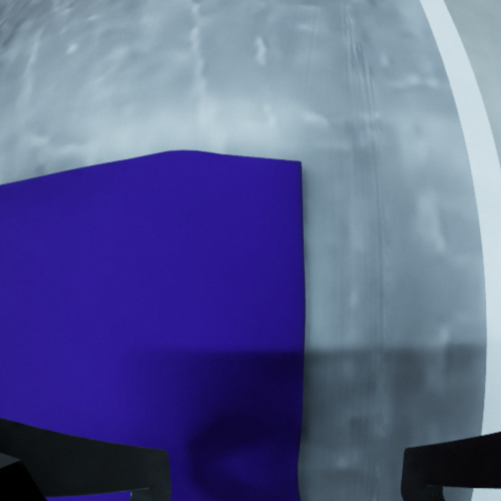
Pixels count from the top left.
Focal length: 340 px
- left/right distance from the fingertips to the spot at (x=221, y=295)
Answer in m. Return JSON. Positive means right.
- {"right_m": -0.019}
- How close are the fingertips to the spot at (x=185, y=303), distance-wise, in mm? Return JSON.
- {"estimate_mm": 57}
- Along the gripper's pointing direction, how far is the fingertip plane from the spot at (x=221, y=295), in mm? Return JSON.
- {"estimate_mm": 9}
